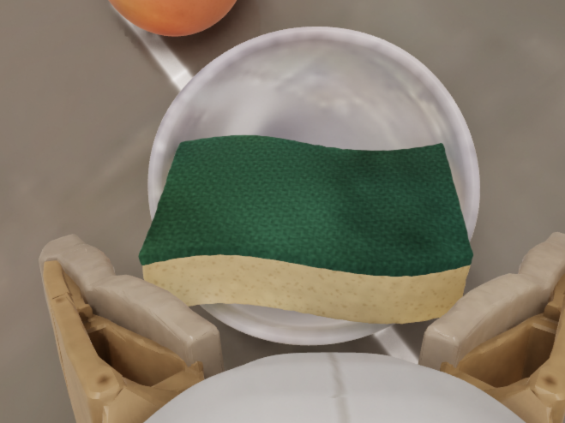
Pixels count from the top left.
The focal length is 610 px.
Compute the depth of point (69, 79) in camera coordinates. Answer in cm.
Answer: 32.4cm from the camera.
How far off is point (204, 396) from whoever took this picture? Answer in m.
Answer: I'd say 0.105m.
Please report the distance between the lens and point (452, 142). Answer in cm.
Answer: 24.0cm or so.
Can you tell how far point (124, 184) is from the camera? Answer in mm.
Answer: Close to 312mm.
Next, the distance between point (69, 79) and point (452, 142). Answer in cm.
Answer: approx 20.5cm
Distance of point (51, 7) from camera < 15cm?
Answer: no
